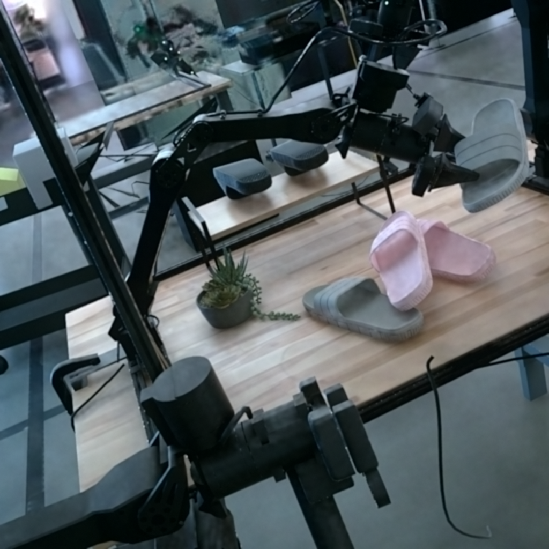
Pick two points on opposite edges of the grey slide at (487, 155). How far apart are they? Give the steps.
Actual size ≈ 10.4 cm
Opposite edges: (456, 160), (527, 150)
Size in the image = √((527 - 456)² + (160 - 150)²) = 72 px
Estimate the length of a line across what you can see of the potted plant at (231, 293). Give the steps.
Actual size ≈ 14.7 cm
Opposite edges: (215, 328), (248, 260)
Size in the image = √((248 - 215)² + (328 - 260)²) = 76 px
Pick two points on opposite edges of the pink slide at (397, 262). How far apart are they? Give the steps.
Actual size ≈ 9.3 cm
Opposite edges: (379, 272), (426, 248)
Size in the image = √((426 - 379)² + (272 - 248)²) = 53 px
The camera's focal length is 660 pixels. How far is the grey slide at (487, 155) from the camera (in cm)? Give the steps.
Depth = focal length × actual size / size in the image = 660 × 10.4 / 72 = 95.3 cm
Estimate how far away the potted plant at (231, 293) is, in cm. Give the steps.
Depth = focal length × actual size / size in the image = 660 × 14.7 / 76 = 127.7 cm
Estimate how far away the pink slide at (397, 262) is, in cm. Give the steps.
Depth = focal length × actual size / size in the image = 660 × 9.3 / 53 = 115.8 cm
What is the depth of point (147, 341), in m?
0.806
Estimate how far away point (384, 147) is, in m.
1.011
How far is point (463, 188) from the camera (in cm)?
102.8
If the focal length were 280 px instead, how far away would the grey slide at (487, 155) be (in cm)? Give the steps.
Depth = focal length × actual size / size in the image = 280 × 10.4 / 72 = 40.4 cm
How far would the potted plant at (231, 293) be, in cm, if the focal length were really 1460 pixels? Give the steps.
Depth = focal length × actual size / size in the image = 1460 × 14.7 / 76 = 282.4 cm
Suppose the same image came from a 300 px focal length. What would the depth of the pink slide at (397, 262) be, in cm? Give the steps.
Depth = focal length × actual size / size in the image = 300 × 9.3 / 53 = 52.6 cm
